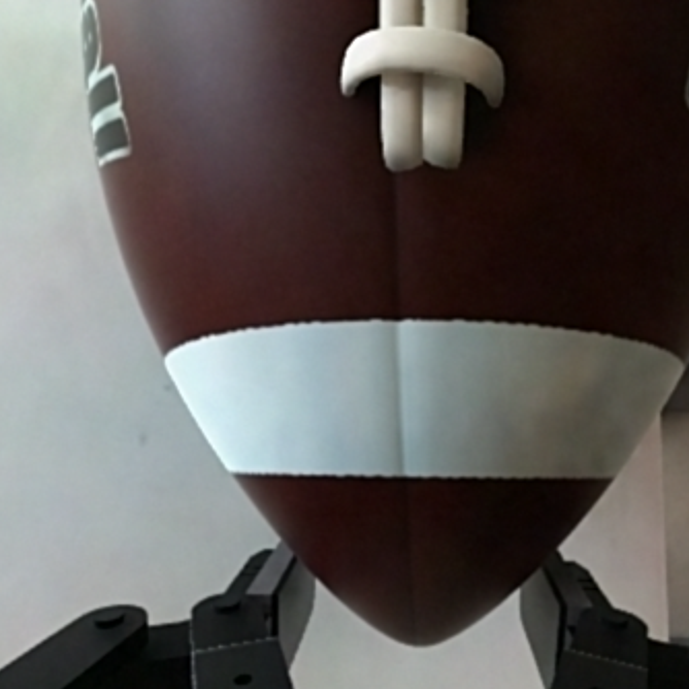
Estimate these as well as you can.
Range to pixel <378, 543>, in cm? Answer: 10 centimetres
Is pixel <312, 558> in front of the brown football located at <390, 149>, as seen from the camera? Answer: no
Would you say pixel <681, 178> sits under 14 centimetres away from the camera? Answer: yes
